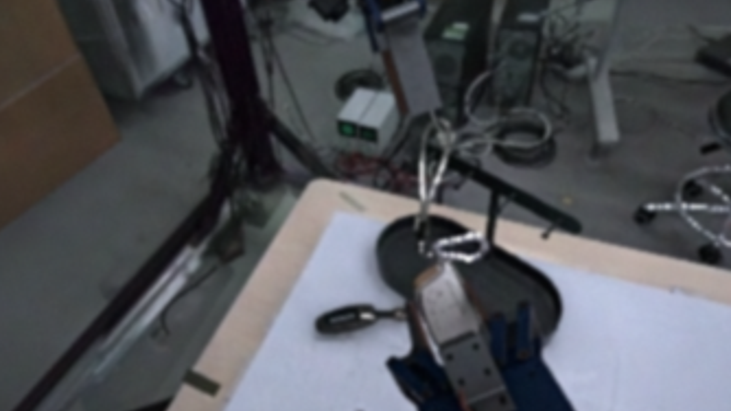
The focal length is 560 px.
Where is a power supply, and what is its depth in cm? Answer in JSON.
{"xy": [351, 116], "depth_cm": 193.6}
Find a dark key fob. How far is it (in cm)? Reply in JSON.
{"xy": [349, 313], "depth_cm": 82.3}
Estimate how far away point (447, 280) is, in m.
0.429
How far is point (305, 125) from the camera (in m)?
2.190
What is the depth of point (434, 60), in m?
1.917
